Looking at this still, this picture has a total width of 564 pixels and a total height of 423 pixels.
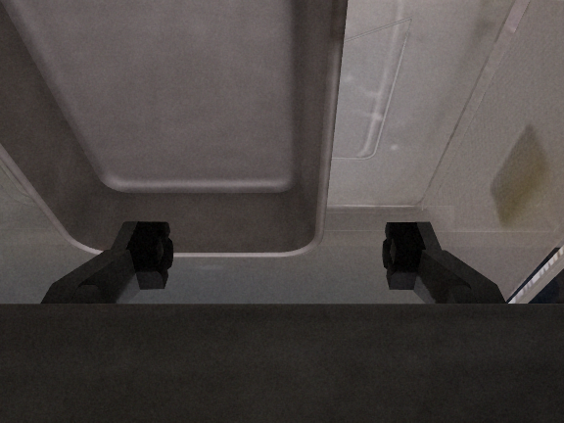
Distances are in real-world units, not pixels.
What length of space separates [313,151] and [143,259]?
0.146m

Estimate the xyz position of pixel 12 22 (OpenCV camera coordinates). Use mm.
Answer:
(-138, -97, 243)

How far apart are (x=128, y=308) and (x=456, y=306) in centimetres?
8.1

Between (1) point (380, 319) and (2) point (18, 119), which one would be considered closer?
(1) point (380, 319)

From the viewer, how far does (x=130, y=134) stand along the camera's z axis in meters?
0.319

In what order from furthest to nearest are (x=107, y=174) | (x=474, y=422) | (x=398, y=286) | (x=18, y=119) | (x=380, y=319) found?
(x=107, y=174) > (x=18, y=119) > (x=398, y=286) > (x=380, y=319) > (x=474, y=422)

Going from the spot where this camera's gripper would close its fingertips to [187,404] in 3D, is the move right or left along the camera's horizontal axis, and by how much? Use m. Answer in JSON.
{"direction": "left", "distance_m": 0.018}

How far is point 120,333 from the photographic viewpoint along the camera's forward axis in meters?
0.109

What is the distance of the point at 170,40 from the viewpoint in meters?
0.257

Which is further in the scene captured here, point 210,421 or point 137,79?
point 137,79

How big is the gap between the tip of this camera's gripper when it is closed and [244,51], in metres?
0.137

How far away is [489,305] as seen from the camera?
0.116 metres

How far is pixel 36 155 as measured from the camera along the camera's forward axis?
28.0cm

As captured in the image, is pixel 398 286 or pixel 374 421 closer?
pixel 374 421

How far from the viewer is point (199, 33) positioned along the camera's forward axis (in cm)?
25.3

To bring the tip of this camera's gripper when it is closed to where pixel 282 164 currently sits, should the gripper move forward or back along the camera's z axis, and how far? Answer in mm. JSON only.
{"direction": "forward", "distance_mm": 174}

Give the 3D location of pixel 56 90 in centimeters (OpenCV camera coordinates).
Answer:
(-13.5, -7.3, 28.4)

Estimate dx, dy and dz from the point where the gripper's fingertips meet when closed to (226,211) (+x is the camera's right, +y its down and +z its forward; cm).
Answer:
(-4.1, -0.8, 19.0)

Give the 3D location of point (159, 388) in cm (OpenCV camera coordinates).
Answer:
(-2.6, 3.7, 9.8)

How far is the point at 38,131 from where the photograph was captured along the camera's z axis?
27.8cm

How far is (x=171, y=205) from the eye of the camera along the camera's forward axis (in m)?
0.361

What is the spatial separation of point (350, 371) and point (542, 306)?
2.11 inches

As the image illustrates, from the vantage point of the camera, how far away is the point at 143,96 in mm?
291

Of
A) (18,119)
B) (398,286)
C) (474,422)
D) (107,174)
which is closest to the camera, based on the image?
(474,422)

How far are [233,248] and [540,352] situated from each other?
26.1 centimetres

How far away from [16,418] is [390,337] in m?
0.079

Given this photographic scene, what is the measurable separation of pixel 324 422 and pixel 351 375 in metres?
0.012
